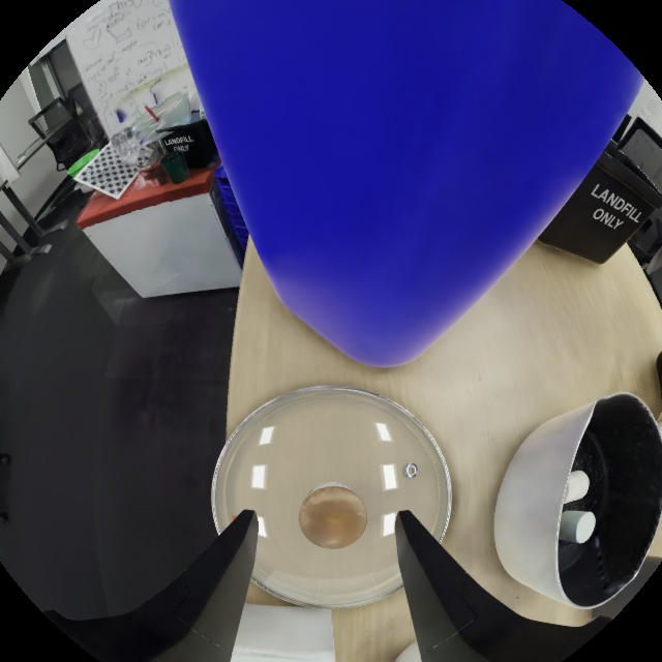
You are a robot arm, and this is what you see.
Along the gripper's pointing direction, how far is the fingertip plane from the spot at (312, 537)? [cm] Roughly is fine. 2 cm.
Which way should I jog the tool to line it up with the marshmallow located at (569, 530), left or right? Right.
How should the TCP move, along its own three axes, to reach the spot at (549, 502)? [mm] Right: 130 mm / down: 37 mm / forward: 12 mm.
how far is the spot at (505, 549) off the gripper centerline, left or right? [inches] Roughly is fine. Right: 5 in.
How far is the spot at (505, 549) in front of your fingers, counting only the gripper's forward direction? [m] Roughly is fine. 0.02 m.
